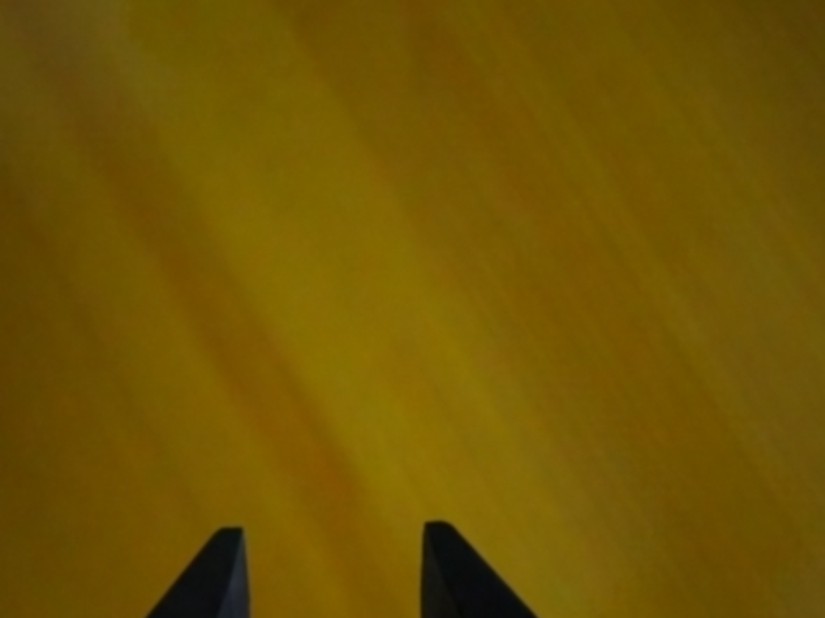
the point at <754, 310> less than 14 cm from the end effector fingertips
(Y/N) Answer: N
